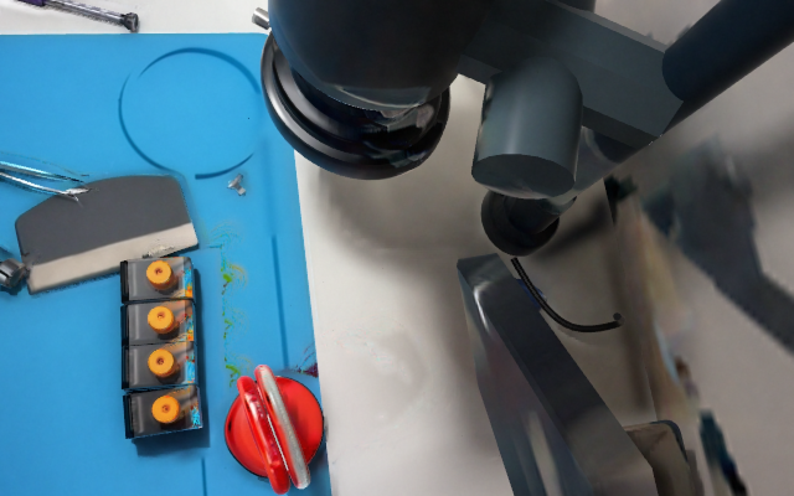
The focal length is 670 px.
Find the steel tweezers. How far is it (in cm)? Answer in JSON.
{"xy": [35, 172], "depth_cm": 38.2}
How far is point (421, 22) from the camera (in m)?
0.22
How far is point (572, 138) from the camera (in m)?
0.25
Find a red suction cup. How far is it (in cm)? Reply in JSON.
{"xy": [281, 427], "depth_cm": 31.3}
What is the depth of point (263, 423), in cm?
31.5
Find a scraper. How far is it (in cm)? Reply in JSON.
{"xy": [70, 232], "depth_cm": 38.1}
